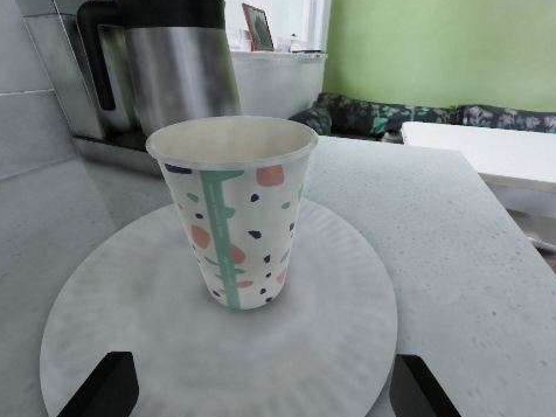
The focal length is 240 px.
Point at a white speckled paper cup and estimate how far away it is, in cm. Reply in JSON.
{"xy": [227, 229], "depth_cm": 11.5}
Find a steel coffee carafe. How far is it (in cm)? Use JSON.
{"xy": [189, 85], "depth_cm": 29.5}
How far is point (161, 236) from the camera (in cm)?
21.7
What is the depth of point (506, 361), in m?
0.137
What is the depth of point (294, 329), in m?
0.151
